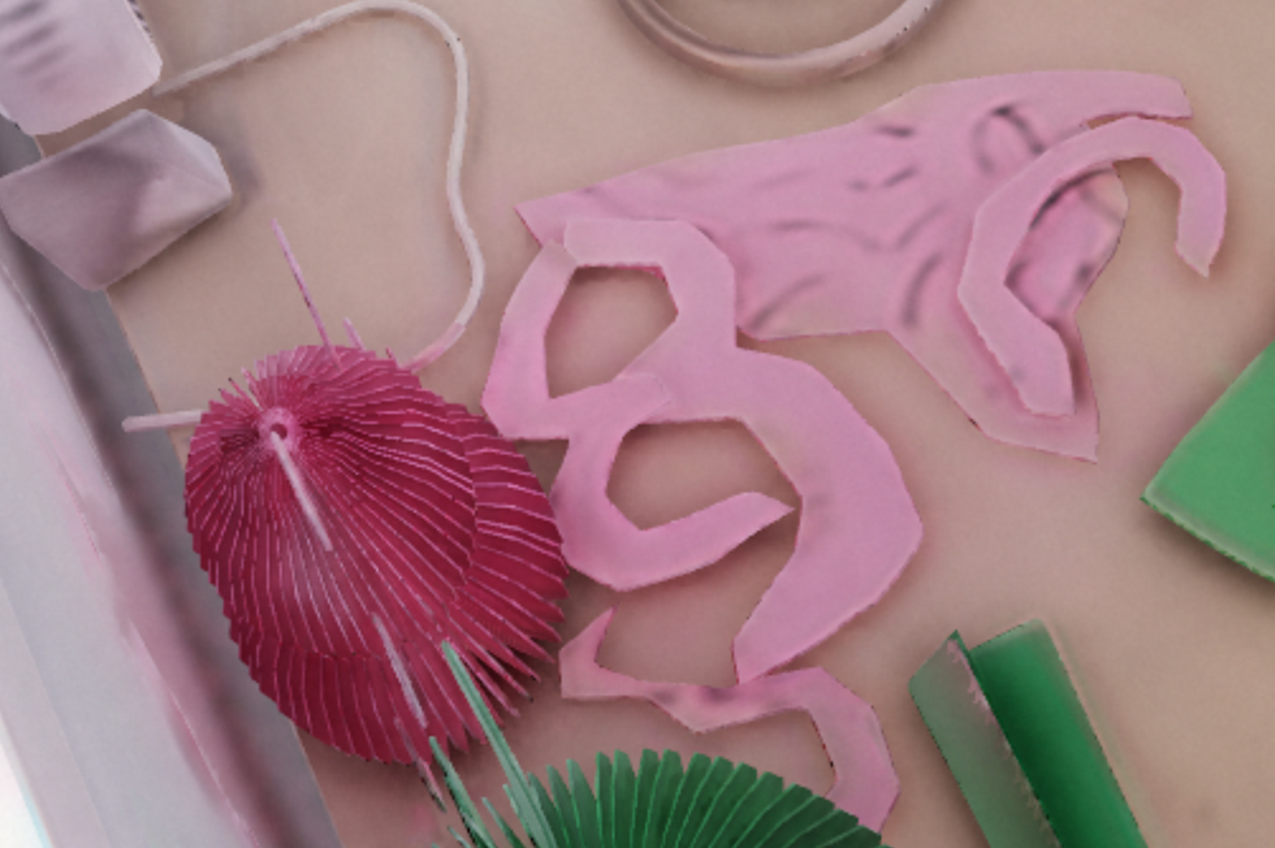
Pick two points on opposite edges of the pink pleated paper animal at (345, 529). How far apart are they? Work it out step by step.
Real span ≈ 6.9 cm
Edge pixels: (238, 644), (464, 404)
Span in the image = sqrt((464 - 238)^2 + (644 - 404)^2) = 330 px
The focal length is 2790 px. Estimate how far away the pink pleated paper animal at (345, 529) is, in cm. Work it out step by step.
Depth = focal length * real span / span in the image = 2790 * 6.9 / 330 = 58.3 cm
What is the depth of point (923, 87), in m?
0.649
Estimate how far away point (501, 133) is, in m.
0.655
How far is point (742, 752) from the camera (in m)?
0.576
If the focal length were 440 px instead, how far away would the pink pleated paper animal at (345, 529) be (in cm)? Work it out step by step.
Depth = focal length * real span / span in the image = 440 * 6.9 / 330 = 9.2 cm
